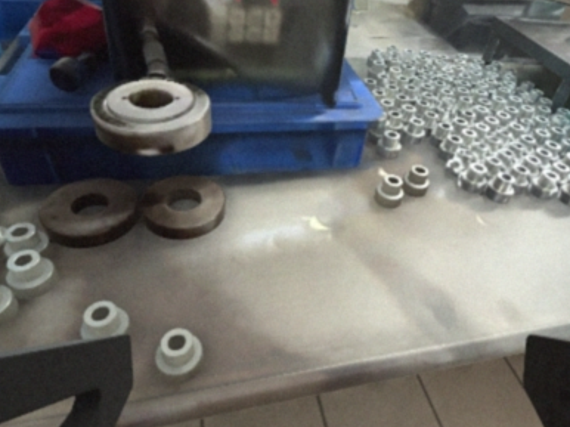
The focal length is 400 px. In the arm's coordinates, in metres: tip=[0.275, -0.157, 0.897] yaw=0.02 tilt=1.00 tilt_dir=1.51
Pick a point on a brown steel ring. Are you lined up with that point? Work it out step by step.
Brown steel ring: pixel (111, 225)
Spot straight below the gripper: below the image
Offset right in the image ~ -0.155 m
Offset up in the image ~ 0.184 m
Image right, in the arm's axes = (cos(yaw), sin(yaw)) = (cos(0.02), sin(0.02)) = (1.000, 0.020)
Image up, in the arm's axes = (-sin(yaw), cos(yaw)) = (-0.020, 1.000)
Move = offset right * image right + offset up * image up = -0.155 * (1.000, 0.020) + 0.184 * (-0.020, 1.000) = (-0.159, 0.181) m
New position = tip + move = (0.275, -0.157) + (-0.159, 0.181) = (0.116, 0.024) m
Length of the move = sqrt((-0.159)**2 + 0.181**2) = 0.241 m
Lined up (within 0.02 m)? 0.241 >= 0.02, so no
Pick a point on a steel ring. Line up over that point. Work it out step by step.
Steel ring: pixel (176, 108)
Spot straight below the gripper: below the image
Offset right in the image ~ -0.104 m
Offset up in the image ~ 0.223 m
Image right, in the arm's axes = (cos(yaw), sin(yaw)) = (cos(0.02), sin(0.02)) = (1.000, 0.020)
Image up, in the arm's axes = (-sin(yaw), cos(yaw)) = (-0.020, 1.000)
Move = offset right * image right + offset up * image up = -0.104 * (1.000, 0.020) + 0.223 * (-0.020, 1.000) = (-0.108, 0.221) m
New position = tip + move = (0.275, -0.157) + (-0.108, 0.221) = (0.167, 0.064) m
Length of the move = sqrt((-0.108)**2 + 0.221**2) = 0.246 m
Already lined up (within 0.02 m)? 0.246 >= 0.02, so no
